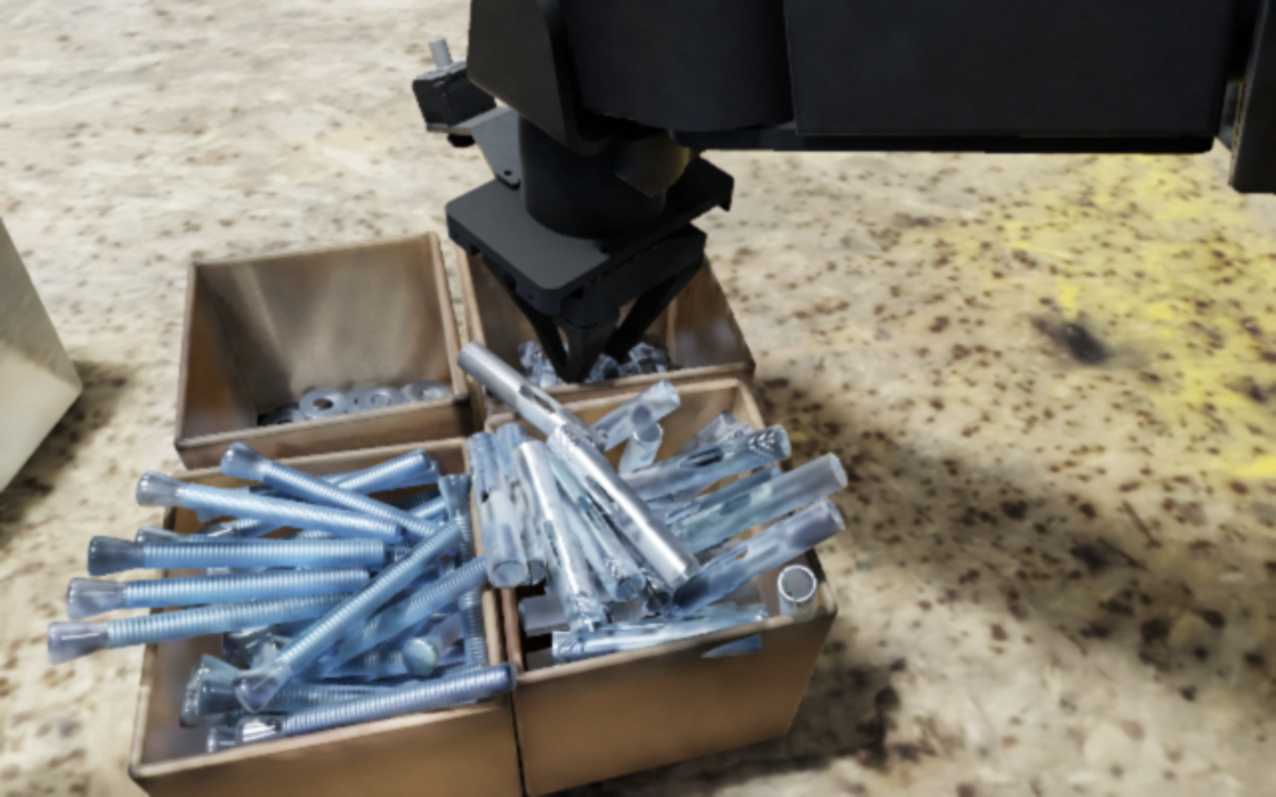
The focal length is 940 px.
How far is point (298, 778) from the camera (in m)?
0.30
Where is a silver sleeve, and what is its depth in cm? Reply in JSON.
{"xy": [658, 552], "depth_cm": 31.1}
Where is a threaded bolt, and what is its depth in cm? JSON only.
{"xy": [270, 475], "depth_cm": 33.0}
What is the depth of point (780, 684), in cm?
35.7
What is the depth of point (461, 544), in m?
0.34
